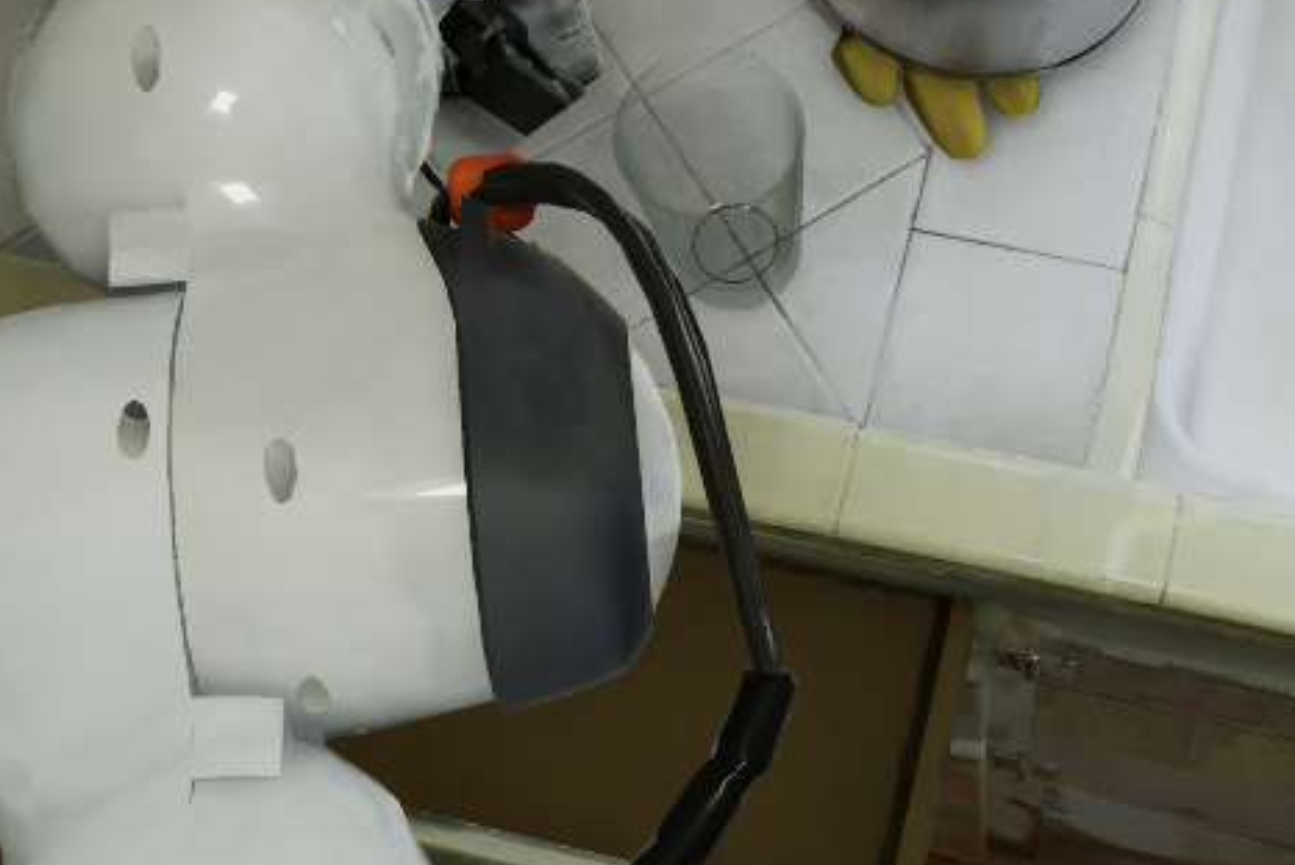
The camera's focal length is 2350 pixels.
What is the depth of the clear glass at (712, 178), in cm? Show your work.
Physical size ≈ 8.1 cm
Edge pixels: (622, 178), (803, 178)
Size in pixels = 803 - 622 = 181 px
Depth = focal length · physical size / size in pixels = 2350 · 8.1 / 181 = 105.2 cm
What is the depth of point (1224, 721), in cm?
129.7
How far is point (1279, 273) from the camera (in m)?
1.349
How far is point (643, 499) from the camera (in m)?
0.535
